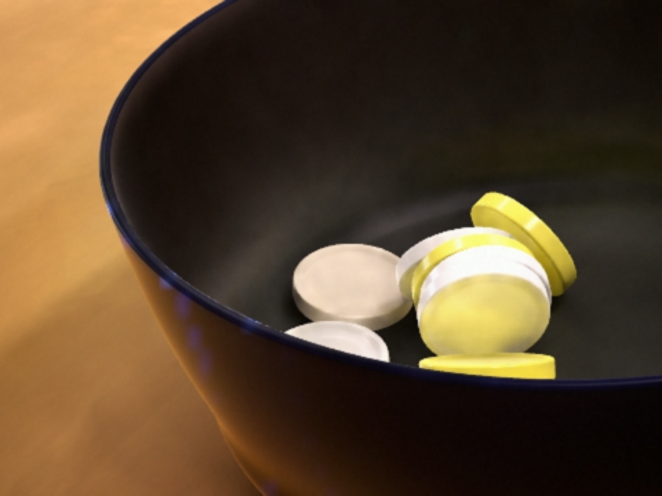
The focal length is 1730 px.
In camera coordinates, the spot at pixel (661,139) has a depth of 0.393 m.
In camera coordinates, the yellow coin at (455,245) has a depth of 0.345 m.
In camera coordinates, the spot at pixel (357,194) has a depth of 0.393 m.
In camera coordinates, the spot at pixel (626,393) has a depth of 0.246 m.
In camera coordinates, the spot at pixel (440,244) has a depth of 0.350 m.
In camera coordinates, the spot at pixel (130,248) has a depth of 0.290 m.
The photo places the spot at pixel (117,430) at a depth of 0.354 m.
